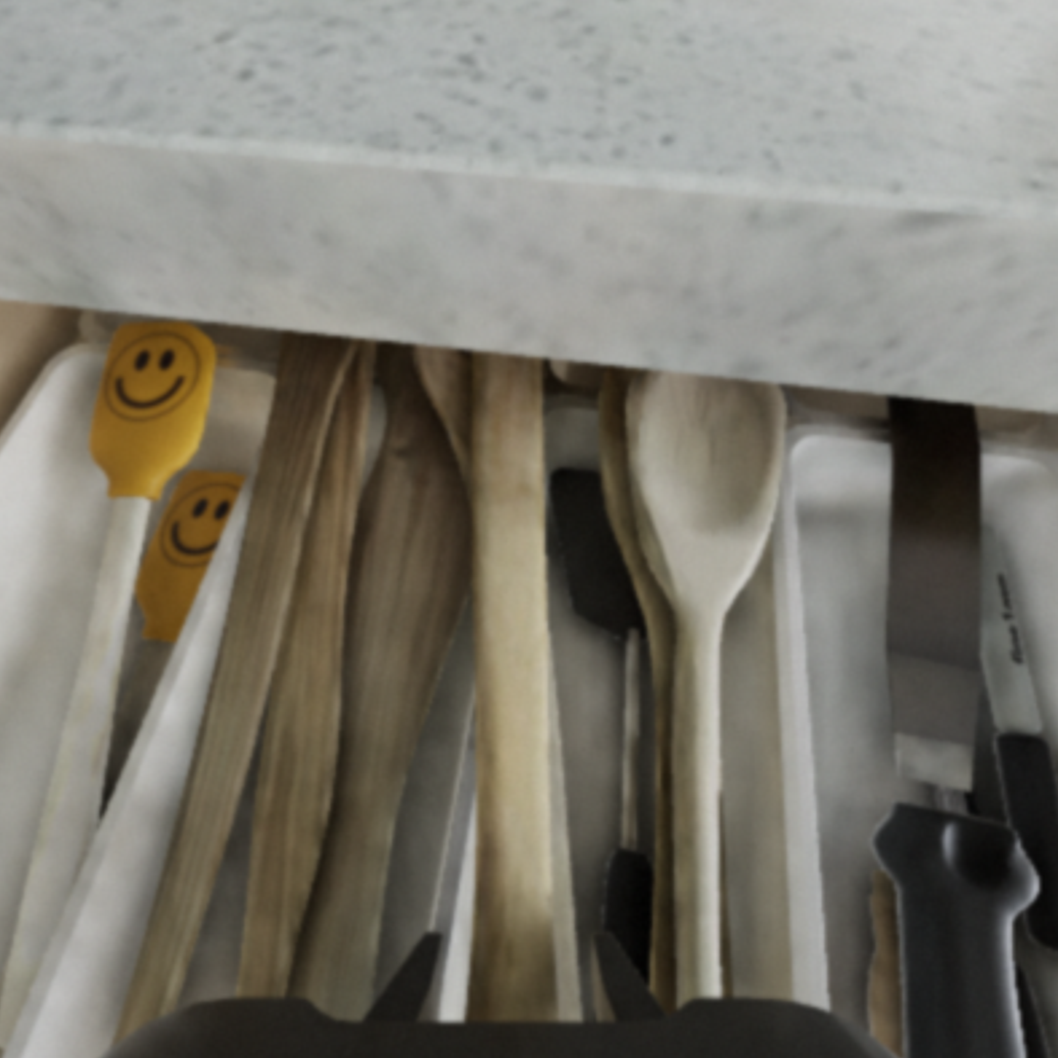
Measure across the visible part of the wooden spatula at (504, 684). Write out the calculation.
True size ≈ 1.9 cm
Opposite edges: (475, 684), (547, 684)
Size in the image = 547 − 475 = 72 px
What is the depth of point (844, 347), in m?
0.09
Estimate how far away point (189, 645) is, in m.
0.16
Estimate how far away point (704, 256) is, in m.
0.08
